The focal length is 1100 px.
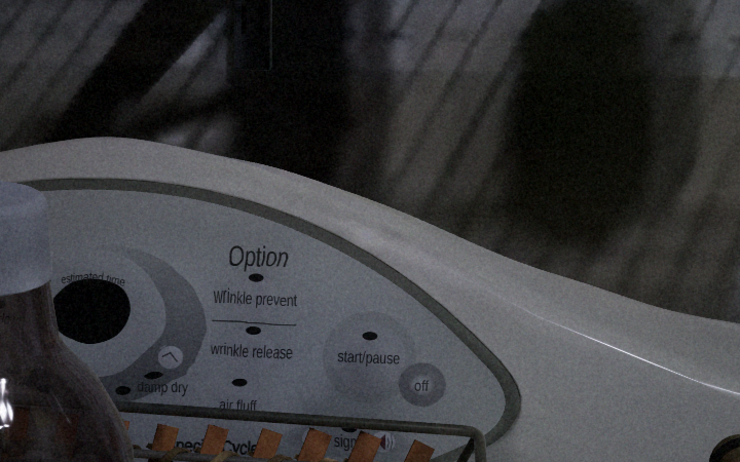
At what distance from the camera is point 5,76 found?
74.5cm

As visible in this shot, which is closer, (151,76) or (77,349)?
(77,349)

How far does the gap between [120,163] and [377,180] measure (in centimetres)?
30.0

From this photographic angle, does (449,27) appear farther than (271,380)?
Yes

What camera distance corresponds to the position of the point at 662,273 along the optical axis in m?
0.77

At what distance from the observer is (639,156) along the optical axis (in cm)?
75.1

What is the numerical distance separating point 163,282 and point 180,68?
307 mm

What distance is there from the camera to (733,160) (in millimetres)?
751

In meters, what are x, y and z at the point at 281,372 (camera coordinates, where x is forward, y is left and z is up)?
(0.456, 0.037, -0.058)

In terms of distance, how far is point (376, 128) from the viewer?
2.460 feet

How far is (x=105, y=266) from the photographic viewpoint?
47.0 centimetres

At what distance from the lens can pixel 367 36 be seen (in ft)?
2.41

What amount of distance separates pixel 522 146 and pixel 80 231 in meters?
0.36

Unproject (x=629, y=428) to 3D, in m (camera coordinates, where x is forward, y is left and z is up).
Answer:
(0.447, -0.105, -0.080)

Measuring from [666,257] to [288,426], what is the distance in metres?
0.40

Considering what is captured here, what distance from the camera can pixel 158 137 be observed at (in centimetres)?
75.4
